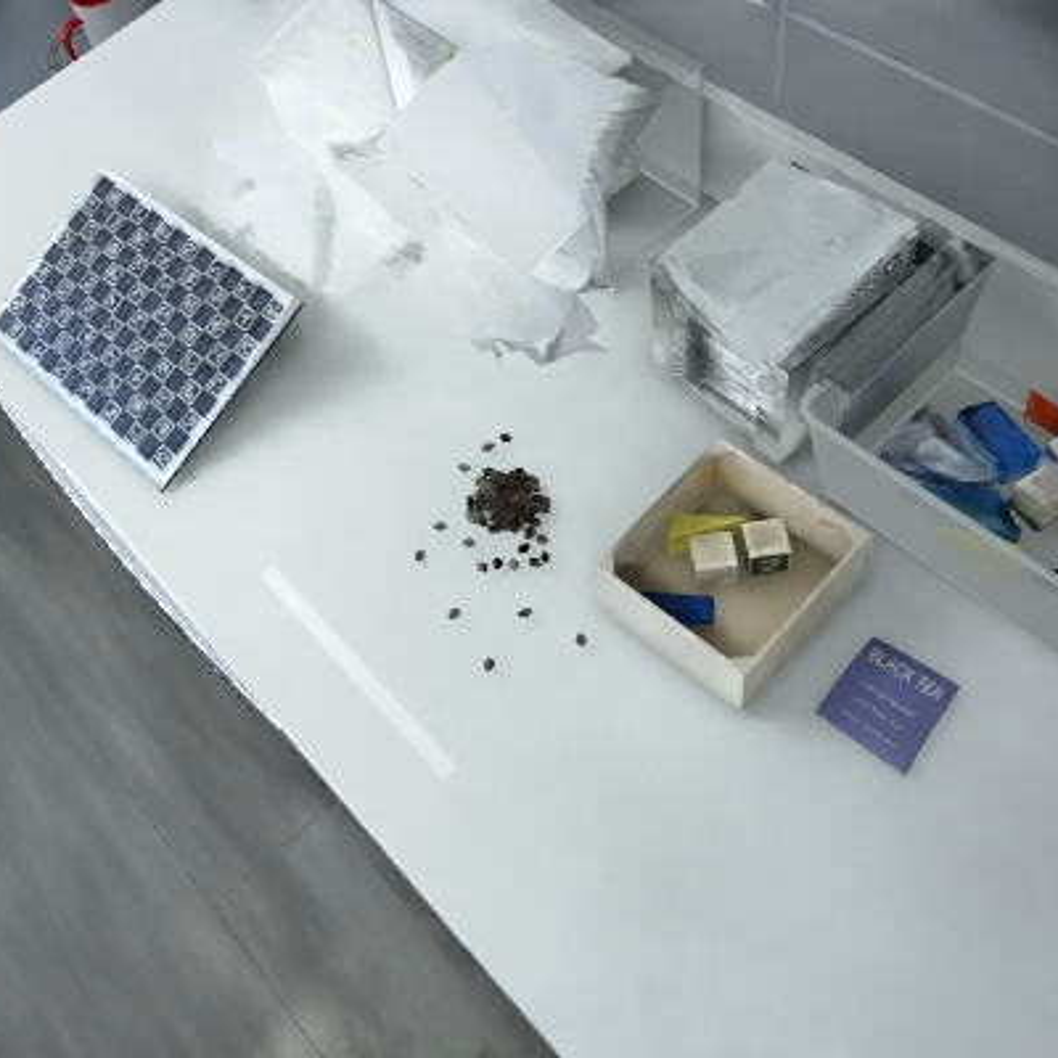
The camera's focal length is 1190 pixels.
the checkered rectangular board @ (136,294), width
Just about 20.2 cm.

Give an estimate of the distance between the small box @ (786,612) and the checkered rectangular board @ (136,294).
It comes to 63.8 cm.

